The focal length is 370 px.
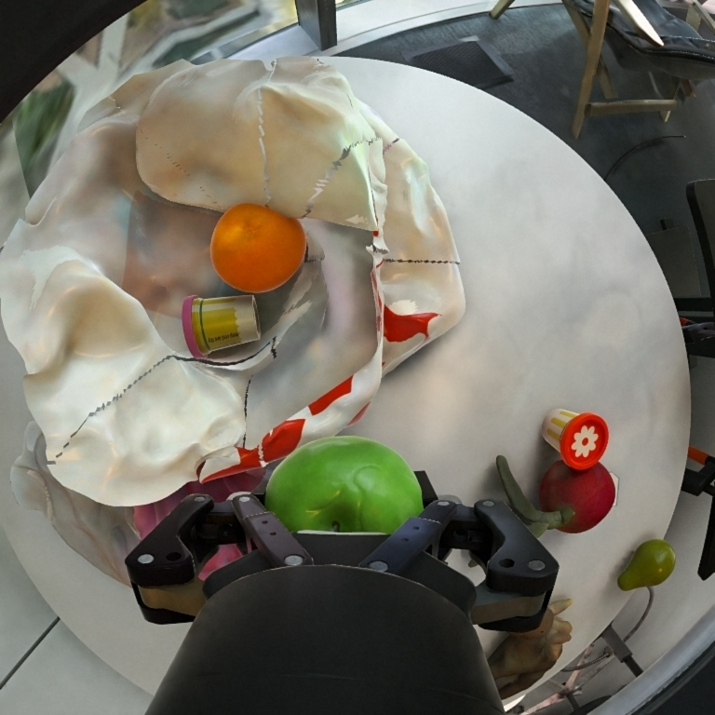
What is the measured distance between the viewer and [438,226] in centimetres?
26.7

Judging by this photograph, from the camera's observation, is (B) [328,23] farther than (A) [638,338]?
Yes

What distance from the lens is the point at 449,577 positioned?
95 mm

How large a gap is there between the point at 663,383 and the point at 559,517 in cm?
21.7

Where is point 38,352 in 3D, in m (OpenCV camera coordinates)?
(-0.198, -0.003, 0.166)

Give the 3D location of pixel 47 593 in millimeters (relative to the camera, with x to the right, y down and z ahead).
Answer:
(-498, 379, 346)

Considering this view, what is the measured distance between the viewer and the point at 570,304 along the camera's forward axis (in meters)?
0.314

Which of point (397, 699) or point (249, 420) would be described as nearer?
point (397, 699)

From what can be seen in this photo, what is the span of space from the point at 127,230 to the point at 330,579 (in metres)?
0.329

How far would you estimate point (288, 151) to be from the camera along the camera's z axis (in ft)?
0.688

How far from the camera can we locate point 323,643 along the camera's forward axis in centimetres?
4.5

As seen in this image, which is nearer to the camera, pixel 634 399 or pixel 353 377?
pixel 353 377

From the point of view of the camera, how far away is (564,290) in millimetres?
313

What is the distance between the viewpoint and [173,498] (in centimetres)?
27.8

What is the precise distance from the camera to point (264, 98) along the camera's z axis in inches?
7.31

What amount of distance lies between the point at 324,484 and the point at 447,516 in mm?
51

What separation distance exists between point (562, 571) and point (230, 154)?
1.794ft
